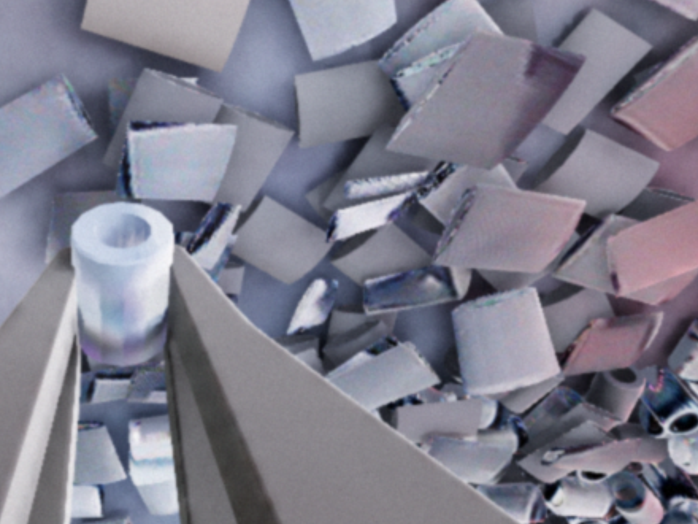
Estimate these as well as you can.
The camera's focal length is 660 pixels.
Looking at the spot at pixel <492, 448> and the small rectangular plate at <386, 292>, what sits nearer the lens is the small rectangular plate at <386, 292>.
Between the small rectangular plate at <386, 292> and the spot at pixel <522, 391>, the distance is 2.6 inches.
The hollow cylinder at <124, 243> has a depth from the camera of 4.0 inches.
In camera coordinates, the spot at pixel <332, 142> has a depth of 6.6 inches.
